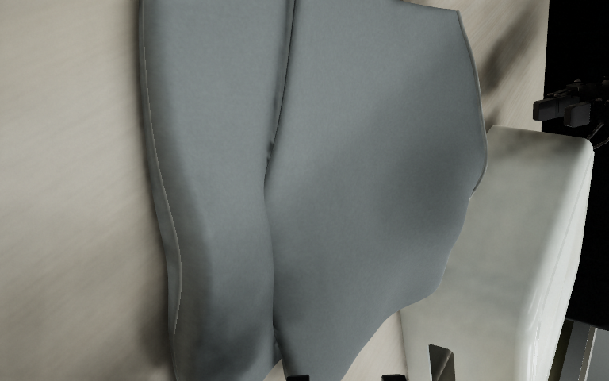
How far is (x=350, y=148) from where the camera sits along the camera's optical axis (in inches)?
8.73

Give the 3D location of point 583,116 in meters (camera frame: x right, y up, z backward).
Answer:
(0.235, 0.063, -0.388)

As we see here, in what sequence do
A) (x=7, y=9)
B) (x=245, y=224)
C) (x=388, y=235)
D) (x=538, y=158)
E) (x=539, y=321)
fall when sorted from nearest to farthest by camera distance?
(x=7, y=9)
(x=245, y=224)
(x=388, y=235)
(x=539, y=321)
(x=538, y=158)

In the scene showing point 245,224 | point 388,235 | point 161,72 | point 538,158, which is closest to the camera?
point 161,72

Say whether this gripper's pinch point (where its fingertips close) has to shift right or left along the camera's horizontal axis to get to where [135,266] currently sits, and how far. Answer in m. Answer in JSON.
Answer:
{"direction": "left", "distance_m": 0.073}

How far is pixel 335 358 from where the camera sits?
0.701 feet

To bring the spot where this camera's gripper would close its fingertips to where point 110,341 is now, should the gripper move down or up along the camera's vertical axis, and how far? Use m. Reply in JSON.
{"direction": "up", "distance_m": 0.024}

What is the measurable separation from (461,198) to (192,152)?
7.15 inches

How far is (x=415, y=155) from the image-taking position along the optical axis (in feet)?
0.874

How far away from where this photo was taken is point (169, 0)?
5.36 inches

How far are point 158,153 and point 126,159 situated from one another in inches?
0.44

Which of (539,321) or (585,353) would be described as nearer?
(539,321)

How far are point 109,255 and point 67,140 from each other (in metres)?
0.039

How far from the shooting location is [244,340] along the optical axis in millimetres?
175

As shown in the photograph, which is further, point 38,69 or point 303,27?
point 303,27

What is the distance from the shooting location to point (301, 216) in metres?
0.196

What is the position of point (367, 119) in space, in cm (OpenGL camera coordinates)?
(3.2, 3.6, -23.6)

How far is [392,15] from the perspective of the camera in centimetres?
23.9

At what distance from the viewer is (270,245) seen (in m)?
0.187

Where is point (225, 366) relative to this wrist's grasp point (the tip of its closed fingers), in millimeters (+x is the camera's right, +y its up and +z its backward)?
(-45, 9, -1)

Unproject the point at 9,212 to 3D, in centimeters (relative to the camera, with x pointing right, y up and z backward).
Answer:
(-7.8, -0.6, -12.1)

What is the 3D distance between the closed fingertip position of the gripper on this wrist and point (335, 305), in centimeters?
4.4

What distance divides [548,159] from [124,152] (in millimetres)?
398

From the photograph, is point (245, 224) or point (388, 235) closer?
point (245, 224)

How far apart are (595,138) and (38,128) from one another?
5.824ft

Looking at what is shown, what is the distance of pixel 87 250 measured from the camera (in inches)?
5.56

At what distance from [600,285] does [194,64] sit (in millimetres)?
1797
